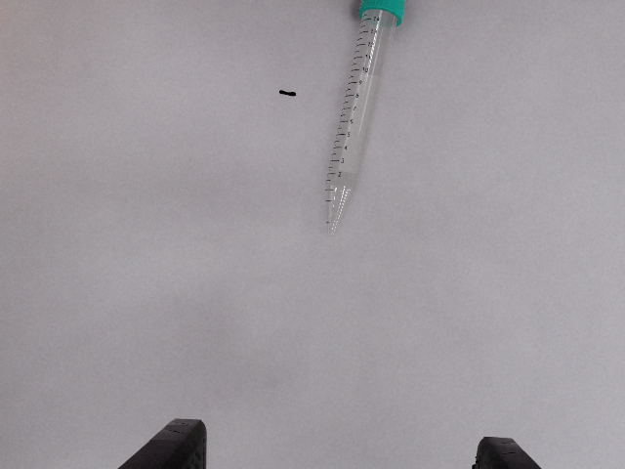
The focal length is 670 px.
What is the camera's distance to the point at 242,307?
1.024 ft

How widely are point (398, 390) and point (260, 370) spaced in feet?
0.209

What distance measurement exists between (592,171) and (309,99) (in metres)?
0.138

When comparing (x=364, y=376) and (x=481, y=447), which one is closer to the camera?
(x=481, y=447)

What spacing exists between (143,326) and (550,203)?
0.199m

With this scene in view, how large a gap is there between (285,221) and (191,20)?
0.113 m

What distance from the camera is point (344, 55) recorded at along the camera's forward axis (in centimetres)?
32.8

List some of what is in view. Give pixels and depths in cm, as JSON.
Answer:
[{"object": "test tube", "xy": [370, 76], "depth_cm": 30.7}]

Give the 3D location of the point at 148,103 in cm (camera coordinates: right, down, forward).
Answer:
(-8.1, -6.5, 33.0)

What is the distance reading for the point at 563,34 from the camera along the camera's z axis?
1.063 ft

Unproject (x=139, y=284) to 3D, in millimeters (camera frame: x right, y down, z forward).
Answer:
(-82, 24, 316)

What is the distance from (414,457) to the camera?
0.298 metres

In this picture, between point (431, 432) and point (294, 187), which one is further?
point (294, 187)

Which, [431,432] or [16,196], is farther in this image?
[16,196]

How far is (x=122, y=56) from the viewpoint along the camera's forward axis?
334 millimetres

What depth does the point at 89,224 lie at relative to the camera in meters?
0.322

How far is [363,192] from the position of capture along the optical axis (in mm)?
317

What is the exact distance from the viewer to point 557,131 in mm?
317
